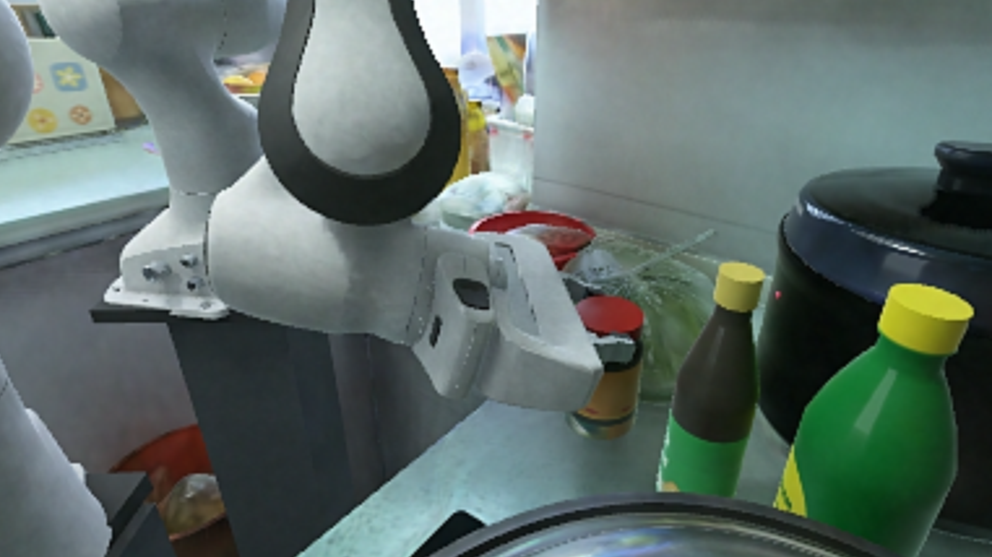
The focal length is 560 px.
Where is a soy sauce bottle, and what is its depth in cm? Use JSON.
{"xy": [727, 389], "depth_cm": 36.1}
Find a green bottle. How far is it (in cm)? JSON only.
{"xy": [878, 451], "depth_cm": 29.7}
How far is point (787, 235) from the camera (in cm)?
47.6
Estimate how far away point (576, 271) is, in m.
0.688
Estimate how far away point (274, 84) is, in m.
0.266
